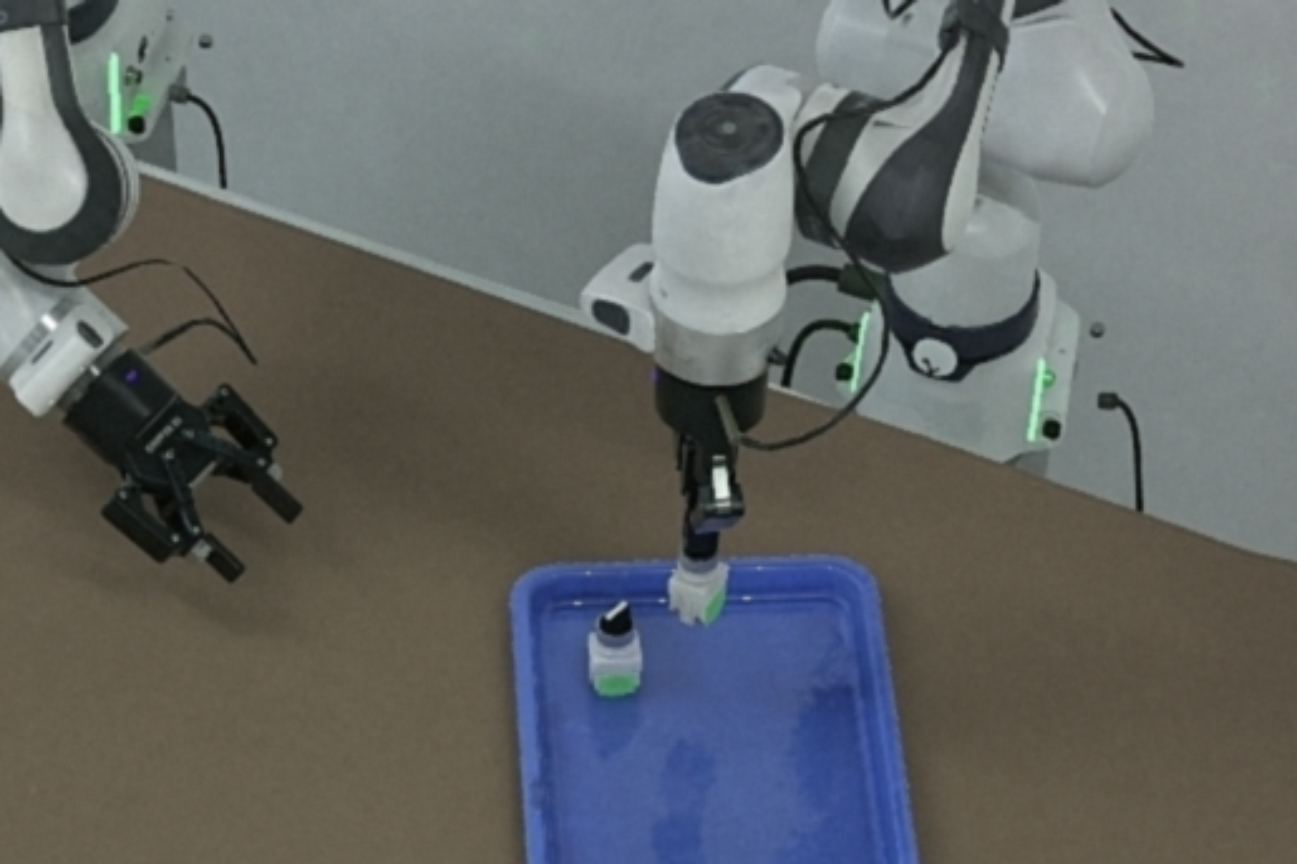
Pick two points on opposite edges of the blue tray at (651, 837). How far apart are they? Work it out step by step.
Actual span ≈ 26.3 cm
Edge pixels: (518, 750), (898, 737)
Span in the image = sqrt((898 - 518)^2 + (750 - 737)^2) = 380 px
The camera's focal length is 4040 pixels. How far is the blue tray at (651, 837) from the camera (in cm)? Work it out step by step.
Depth = focal length * actual span / span in the image = 4040 * 26.3 / 380 = 279.6 cm
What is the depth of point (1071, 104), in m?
2.884
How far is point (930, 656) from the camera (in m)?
2.885
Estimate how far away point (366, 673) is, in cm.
287.4
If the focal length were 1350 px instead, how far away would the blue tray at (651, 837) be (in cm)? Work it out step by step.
Depth = focal length * actual span / span in the image = 1350 * 26.3 / 380 = 93.4 cm
